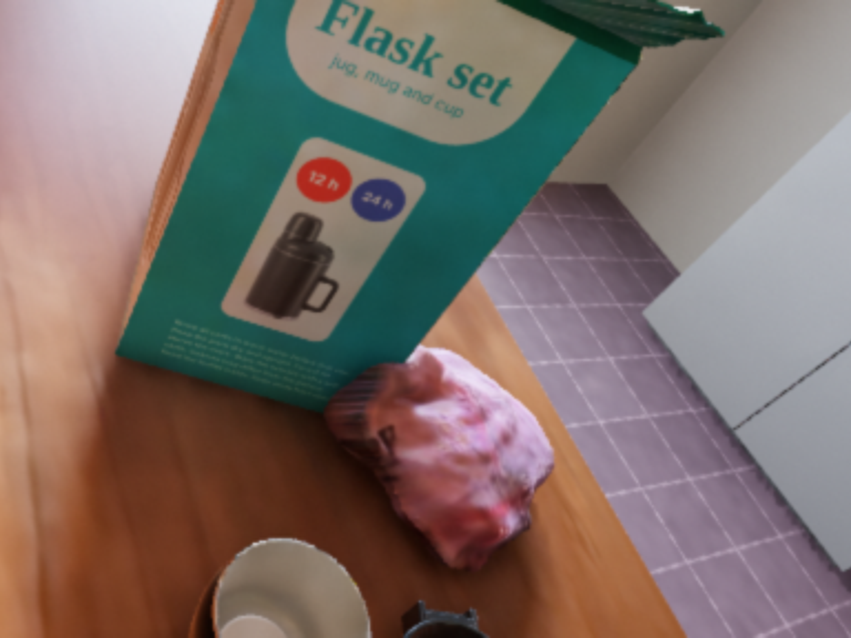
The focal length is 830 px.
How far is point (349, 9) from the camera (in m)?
0.327
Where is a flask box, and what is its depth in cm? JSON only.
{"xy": [402, 138], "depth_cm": 36.9}
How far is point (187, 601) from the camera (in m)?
0.402
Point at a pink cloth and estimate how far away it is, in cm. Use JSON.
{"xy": [419, 430], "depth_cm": 46.8}
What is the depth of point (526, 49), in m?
0.337
